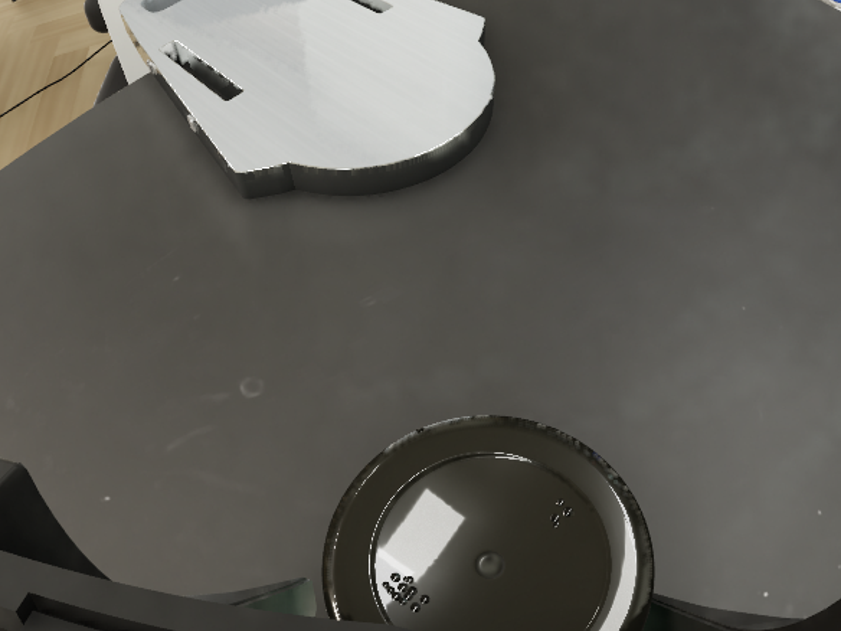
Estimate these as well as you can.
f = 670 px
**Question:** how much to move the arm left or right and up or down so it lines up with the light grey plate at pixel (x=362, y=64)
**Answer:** Move 6.5cm to the left and 10.0cm up to align with the light grey plate.

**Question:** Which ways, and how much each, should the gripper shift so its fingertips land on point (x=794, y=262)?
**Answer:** 15.5cm to the right, 1.8cm up and 17.7cm forward in the gripper frame.

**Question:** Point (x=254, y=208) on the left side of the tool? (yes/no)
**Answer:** Yes

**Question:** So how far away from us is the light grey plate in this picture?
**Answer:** Approximately 36.5cm.

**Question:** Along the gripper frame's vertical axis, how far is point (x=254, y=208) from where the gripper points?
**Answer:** Jog 3.6cm up.

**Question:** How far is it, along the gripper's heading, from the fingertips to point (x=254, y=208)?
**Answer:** 19.8cm from the fingertips.

